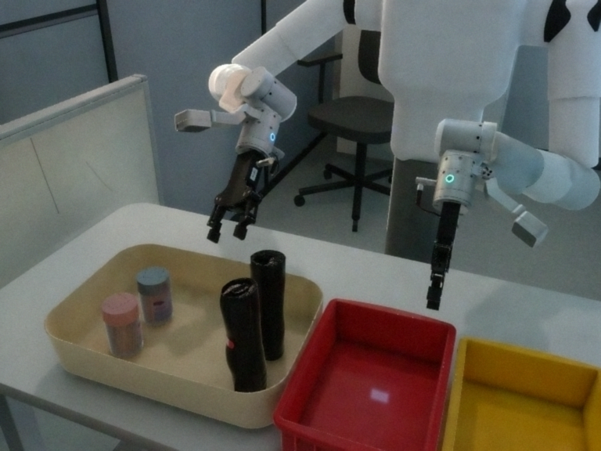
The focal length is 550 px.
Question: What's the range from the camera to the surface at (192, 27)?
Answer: 1965mm.

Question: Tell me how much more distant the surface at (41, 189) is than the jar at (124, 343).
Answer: I'd say 219mm.

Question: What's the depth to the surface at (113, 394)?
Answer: That's 733mm.

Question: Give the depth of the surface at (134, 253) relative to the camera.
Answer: About 904mm from the camera.

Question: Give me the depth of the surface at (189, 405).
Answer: The depth is 685mm.

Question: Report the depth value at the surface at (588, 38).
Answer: It's about 962mm away.

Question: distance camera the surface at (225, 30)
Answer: I'd estimate 2186mm.

